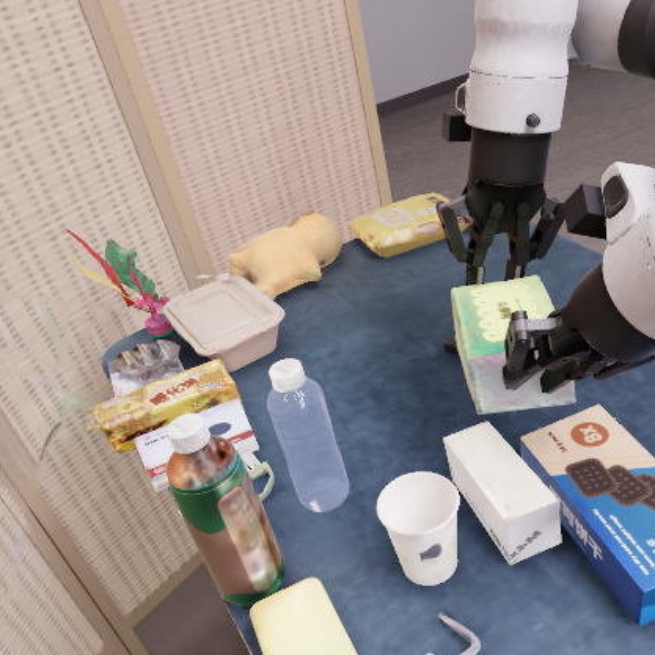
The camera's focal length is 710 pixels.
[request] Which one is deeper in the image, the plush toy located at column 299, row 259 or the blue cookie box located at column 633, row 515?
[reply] Ranking the blue cookie box located at column 633, row 515 and the plush toy located at column 299, row 259 by depth, the farther comes out as the plush toy.
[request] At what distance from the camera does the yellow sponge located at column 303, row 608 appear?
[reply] The scene depth at the yellow sponge located at column 303, row 608 is 616 mm.
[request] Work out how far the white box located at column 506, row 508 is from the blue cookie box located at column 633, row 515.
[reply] The real-world distance between the white box located at column 506, row 508 and the blue cookie box located at column 633, row 515 is approximately 111 mm.
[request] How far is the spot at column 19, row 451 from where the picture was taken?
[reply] Relative to the camera, the spot at column 19, row 451 sits at a depth of 1273 mm.
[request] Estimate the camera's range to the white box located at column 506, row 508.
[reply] The distance from the camera to the white box located at column 506, row 508 is 618 mm.
